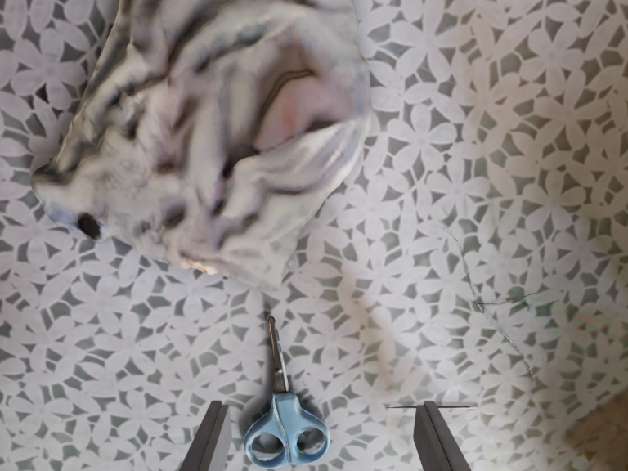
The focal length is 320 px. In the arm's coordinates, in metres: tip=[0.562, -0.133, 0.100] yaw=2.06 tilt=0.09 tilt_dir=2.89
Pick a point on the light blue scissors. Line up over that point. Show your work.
Light blue scissors: at (289, 404)
Spot straight below the gripper: (314, 346)
Error right in the picture ≈ -0.015 m
Error up in the picture ≈ -0.030 m
Picture right, in the arm's axes = (cos(yaw), sin(yaw)) = (cos(2.06), sin(2.06)) = (-0.470, 0.883)
Picture up, in the arm's axes = (-sin(yaw), cos(yaw)) = (-0.883, -0.470)
Move = error right × picture right + error up × picture up = -0.015 × (-0.470, 0.883) + (-0.030) × (-0.883, -0.470) = (0.034, 0.001) m
Target = tip + move = (0.562, -0.133) + (0.034, 0.001) = (0.596, -0.132) m
Distance to move = √(0.034² + 0.001²) = 0.034 m
Lined up before the move (within 0.02 m)? 0.034 ≥ 0.02, so no
